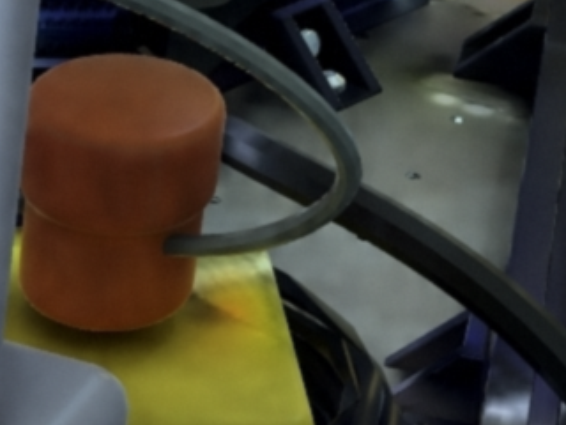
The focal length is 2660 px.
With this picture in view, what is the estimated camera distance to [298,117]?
71.7 centimetres

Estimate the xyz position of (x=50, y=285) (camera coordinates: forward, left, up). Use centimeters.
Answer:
(50.0, 4.4, -1.4)

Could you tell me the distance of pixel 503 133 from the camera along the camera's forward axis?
72.1 centimetres

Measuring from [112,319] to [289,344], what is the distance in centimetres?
3.7

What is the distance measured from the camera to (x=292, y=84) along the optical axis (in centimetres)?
42.5

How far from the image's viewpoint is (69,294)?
0.498 metres

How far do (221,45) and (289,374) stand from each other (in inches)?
4.15

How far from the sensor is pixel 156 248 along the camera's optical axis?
49.6 cm

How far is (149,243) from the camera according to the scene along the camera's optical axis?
495 millimetres

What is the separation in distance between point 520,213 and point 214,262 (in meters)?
0.107

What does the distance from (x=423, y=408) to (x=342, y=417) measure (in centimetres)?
5.9

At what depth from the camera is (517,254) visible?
603 millimetres

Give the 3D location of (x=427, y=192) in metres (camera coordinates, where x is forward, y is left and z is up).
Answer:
(0.685, -0.037, 0.005)

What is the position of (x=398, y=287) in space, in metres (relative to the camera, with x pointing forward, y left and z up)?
(0.636, -0.028, -0.018)

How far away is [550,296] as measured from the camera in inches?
23.74

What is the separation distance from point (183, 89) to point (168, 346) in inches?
1.95

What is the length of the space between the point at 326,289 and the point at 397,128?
97mm

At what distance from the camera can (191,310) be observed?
1.714ft
